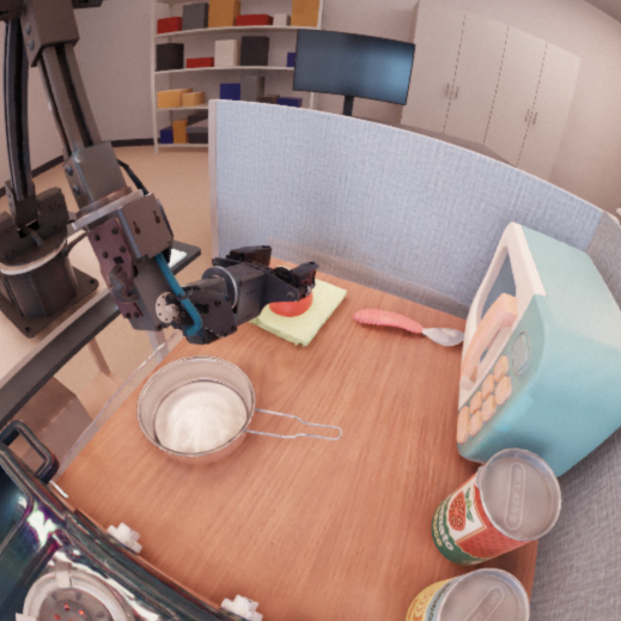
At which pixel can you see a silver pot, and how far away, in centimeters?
(206, 402), 28.8 centimeters

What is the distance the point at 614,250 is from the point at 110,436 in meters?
0.508

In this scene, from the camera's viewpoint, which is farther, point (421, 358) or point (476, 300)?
point (476, 300)

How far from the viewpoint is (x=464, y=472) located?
25.4cm

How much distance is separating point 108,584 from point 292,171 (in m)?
0.573

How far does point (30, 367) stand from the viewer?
29.1 cm

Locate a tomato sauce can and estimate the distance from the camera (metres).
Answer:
[525,509], 0.159 metres

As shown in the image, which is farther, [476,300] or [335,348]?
[476,300]

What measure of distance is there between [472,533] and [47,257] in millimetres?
453

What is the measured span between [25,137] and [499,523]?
47.3cm

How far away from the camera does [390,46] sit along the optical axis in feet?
4.284

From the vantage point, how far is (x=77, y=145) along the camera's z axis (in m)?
0.149

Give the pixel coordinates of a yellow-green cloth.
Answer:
[320, 306]

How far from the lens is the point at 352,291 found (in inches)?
17.28

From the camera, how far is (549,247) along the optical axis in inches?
10.69

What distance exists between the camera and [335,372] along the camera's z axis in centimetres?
33.3

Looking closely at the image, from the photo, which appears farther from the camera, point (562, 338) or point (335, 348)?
point (335, 348)

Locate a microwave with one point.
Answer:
(560,353)

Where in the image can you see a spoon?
(375, 318)

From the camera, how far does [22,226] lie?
0.908 ft

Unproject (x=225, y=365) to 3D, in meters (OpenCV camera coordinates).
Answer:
(-0.075, 0.048, 0.291)

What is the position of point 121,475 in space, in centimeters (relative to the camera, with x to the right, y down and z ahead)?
(-15.3, 13.4, 22.4)
